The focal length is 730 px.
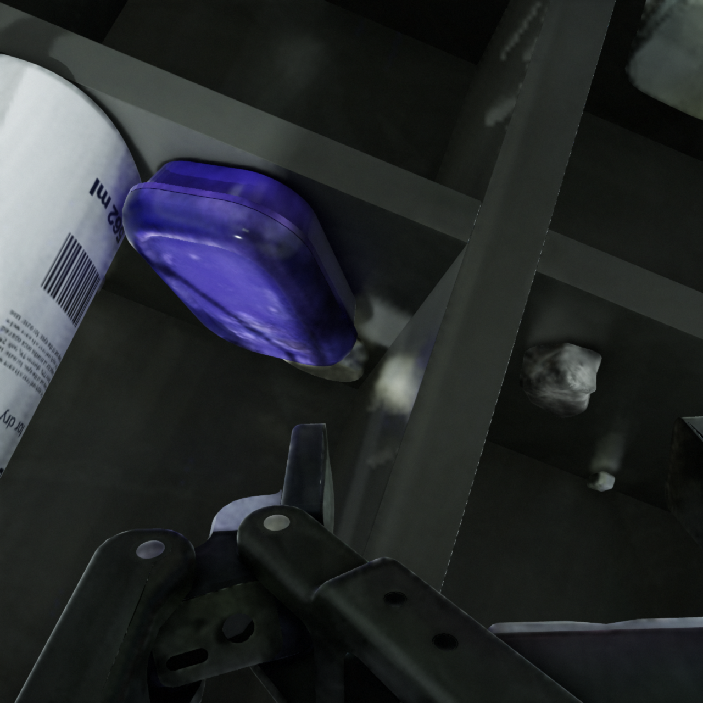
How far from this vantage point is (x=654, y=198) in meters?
0.50

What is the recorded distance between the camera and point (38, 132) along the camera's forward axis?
8.74 inches

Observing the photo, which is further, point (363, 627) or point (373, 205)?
point (373, 205)

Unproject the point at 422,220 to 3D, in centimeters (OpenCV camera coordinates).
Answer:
(2.3, -4.3, 24.0)

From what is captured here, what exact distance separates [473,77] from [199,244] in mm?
324

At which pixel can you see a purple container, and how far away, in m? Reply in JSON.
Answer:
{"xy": [211, 185], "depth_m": 0.238}

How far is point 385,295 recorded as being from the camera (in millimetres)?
298

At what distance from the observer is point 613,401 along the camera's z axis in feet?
1.04

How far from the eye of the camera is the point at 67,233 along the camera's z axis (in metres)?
0.23

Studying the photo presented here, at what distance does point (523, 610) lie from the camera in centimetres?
40.4

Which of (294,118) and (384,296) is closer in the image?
(384,296)

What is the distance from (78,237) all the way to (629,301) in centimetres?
18.3

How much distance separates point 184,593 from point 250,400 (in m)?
0.31

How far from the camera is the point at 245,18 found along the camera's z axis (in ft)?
1.60

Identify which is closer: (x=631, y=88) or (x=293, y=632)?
(x=293, y=632)

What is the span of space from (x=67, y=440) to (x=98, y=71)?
217 millimetres

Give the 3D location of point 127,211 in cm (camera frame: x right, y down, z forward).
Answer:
(-7.5, -4.7, 24.6)

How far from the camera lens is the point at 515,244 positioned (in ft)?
0.80
